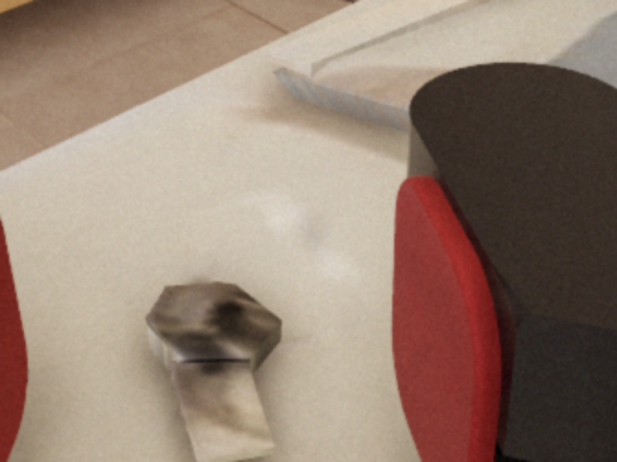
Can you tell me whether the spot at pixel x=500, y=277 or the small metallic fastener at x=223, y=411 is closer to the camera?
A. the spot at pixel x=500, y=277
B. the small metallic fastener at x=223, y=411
A. the spot at pixel x=500, y=277
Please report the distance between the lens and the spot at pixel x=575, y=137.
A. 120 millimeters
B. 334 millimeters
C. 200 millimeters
A. 120 millimeters
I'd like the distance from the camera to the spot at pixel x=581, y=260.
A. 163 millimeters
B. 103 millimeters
B. 103 millimeters
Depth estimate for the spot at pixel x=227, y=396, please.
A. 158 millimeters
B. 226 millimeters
A. 158 millimeters
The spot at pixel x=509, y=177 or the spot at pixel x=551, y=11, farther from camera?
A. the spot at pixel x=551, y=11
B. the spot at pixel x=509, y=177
A. the spot at pixel x=551, y=11
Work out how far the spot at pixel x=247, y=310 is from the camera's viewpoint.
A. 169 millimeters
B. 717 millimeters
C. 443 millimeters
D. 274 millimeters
A. 169 millimeters
